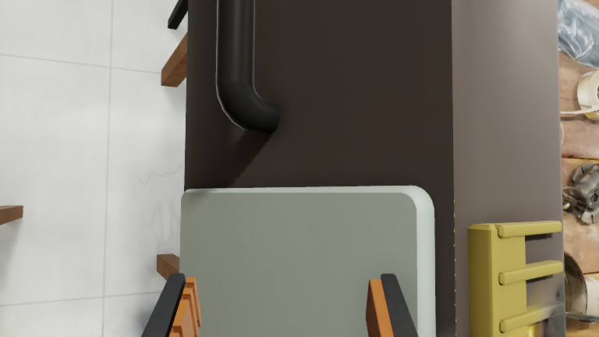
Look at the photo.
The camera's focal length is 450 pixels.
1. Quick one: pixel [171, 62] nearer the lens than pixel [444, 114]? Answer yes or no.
No.
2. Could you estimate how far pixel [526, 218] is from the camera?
6.0in.
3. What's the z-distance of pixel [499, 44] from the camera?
5.9in.
